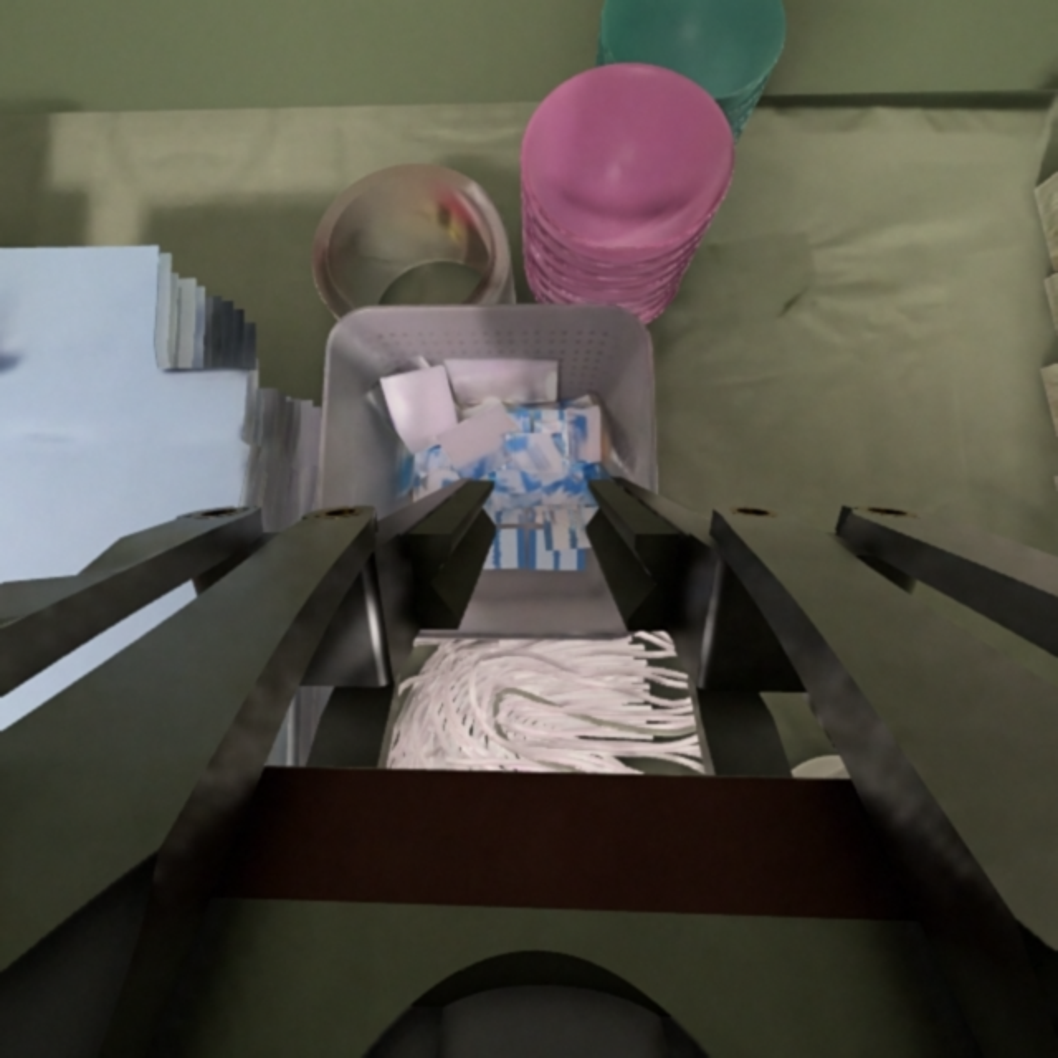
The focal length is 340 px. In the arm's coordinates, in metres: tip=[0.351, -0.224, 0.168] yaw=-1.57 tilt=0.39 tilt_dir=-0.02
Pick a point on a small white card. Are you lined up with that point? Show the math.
Small white card: at (405, 399)
Where the gripper would land: (539, 528)
Offset right in the picture ~ -0.068 m
Offset up in the picture ~ 0.062 m
Picture right, in the arm's axes = (cos(yaw), sin(yaw)) = (cos(-1.57), sin(-1.57)) = (0.001, -1.000)
Picture up, in the arm's axes = (-sin(yaw), cos(yaw)) = (1.000, 0.001)
Move = offset right * picture right + offset up * picture up = -0.068 * (0.001, -1.000) + 0.062 * (1.000, 0.001) = (0.062, 0.068) m
Goal = tip + move = (0.351, -0.224) + (0.062, 0.068) = (0.413, -0.156) m
Length of the move = sqrt(0.062**2 + 0.068**2) = 0.092 m
Lined up (within 0.02 m)? 0.092 >= 0.02, so no
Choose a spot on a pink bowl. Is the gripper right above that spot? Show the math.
Pink bowl: at (609, 139)
Where the gripper would land: (539, 528)
Offset right in the picture ~ 0.031 m
Offset up in the picture ~ 0.170 m
Picture right, in the arm's axes = (cos(yaw), sin(yaw)) = (cos(-1.57), sin(-1.57)) = (0.001, -1.000)
Picture up, in the arm's axes = (-sin(yaw), cos(yaw)) = (1.000, 0.001)
Move = offset right * picture right + offset up * picture up = 0.031 * (0.001, -1.000) + 0.170 * (1.000, 0.001) = (0.170, -0.031) m
Goal = tip + move = (0.351, -0.224) + (0.170, -0.031) = (0.521, -0.255) m
Length of the move = sqrt(0.170**2 + (-0.031)**2) = 0.173 m
Lined up (within 0.02 m)? 0.173 >= 0.02, so no
